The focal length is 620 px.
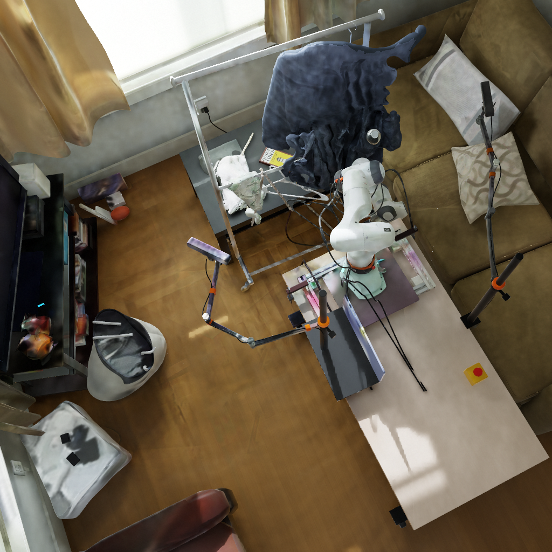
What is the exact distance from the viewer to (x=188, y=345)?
3.492m

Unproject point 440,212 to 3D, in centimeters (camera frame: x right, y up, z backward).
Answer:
(83.9, 32.7, -315.4)

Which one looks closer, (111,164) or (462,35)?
(462,35)

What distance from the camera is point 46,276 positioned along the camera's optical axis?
3.102m

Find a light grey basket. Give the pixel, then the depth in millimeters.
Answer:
(118, 374), 3111 millimeters

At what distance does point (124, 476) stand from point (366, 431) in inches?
56.39

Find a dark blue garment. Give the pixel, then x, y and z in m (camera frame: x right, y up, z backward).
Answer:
(325,103), at (0.202, 0.699, -2.505)

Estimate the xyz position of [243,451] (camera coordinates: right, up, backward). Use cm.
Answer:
(-17.2, -92.8, -326.3)

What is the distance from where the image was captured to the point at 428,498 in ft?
8.029

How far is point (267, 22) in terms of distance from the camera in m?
3.167

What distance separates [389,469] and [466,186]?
56.99 inches

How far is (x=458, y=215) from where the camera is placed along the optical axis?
123.59 inches

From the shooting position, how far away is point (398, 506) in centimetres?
300.6

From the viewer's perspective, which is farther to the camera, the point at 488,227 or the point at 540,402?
the point at 540,402

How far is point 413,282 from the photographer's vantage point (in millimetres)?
2747

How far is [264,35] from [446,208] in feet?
4.308

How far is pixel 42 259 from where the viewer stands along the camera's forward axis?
3.121 meters

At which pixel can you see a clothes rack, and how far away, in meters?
(357,22), 2.206 meters

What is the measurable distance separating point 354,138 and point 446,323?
0.924 metres

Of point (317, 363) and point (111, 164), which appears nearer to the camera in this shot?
point (317, 363)
